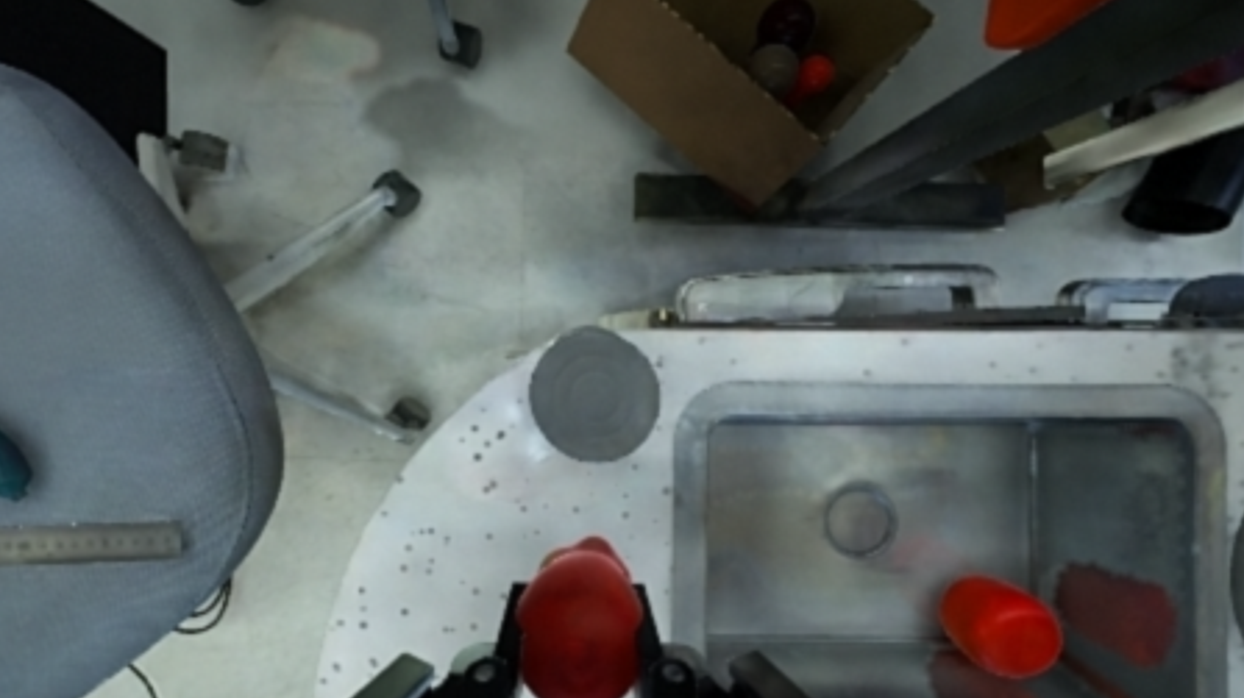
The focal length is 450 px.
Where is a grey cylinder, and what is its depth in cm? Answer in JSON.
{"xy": [577, 396], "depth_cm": 14.6}
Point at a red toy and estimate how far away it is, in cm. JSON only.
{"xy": [596, 615], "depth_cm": 12.7}
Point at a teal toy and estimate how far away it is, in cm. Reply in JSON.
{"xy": [4, 465], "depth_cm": 28.2}
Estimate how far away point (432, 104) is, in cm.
77.1
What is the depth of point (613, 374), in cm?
14.6
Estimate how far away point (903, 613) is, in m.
0.272
